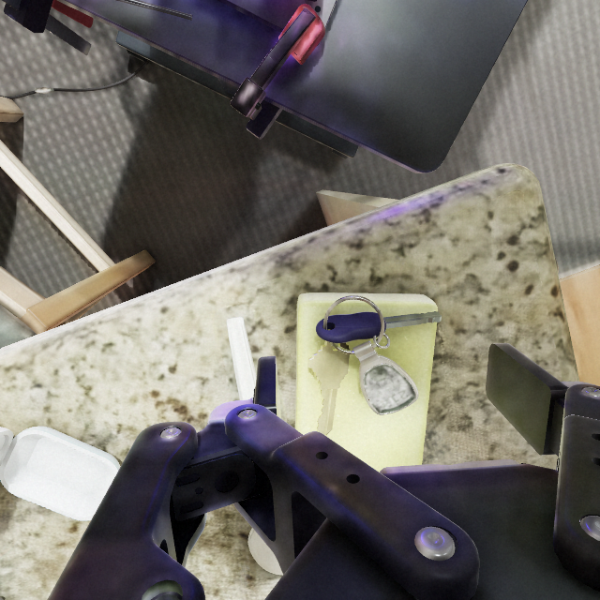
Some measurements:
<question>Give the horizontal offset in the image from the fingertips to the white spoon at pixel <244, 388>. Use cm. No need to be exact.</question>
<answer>Left 6 centimetres</answer>
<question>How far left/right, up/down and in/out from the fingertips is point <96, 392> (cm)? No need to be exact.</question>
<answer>Left 14 centimetres; down 4 centimetres; forward 6 centimetres</answer>
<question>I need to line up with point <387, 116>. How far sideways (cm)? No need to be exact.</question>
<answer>Right 7 centimetres</answer>
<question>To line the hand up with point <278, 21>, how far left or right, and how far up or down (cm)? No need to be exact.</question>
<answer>Left 4 centimetres; up 20 centimetres</answer>
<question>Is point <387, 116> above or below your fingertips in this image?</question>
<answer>Above</answer>
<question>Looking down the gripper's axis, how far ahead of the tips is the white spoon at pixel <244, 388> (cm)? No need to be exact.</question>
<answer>6 centimetres</answer>
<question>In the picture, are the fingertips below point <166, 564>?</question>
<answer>No</answer>
